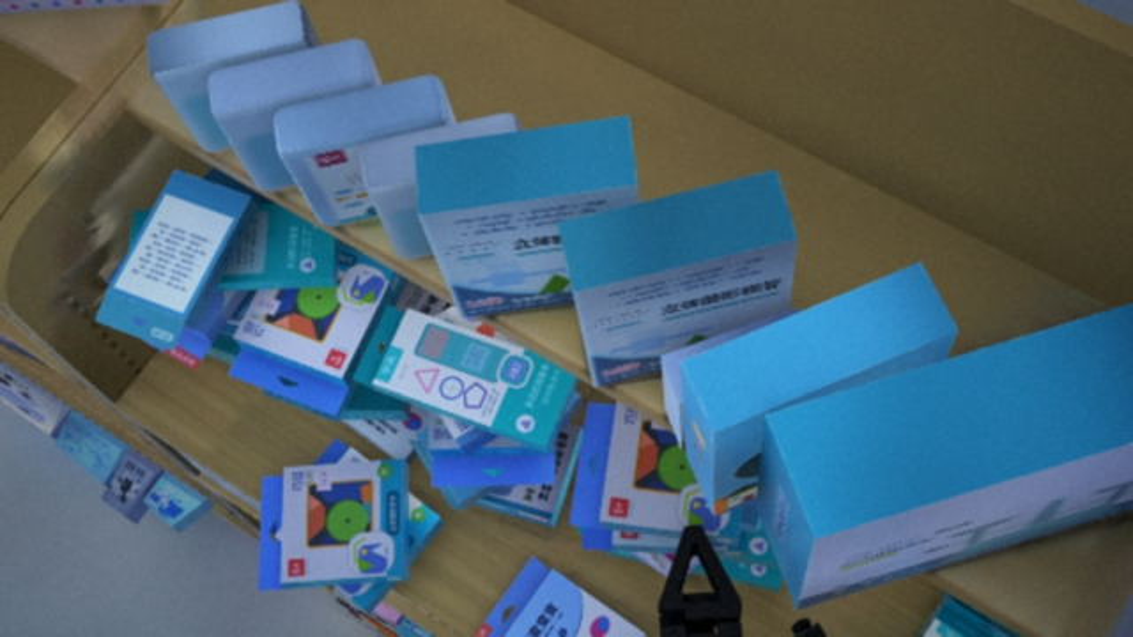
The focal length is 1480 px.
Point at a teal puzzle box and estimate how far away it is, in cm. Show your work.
Position in the image: (363, 526)
Opposite edges: (329, 463), (337, 585)
Apparent size = sqrt((337 - 329)^2 + (585 - 463)^2) = 122 px
Actual size ≈ 11.9 cm
Depth = focal length * actual size / apparent size = 1480 * 11.9 / 122 = 144.4 cm
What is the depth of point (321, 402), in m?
1.360
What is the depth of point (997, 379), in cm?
91.5
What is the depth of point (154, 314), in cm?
131.5
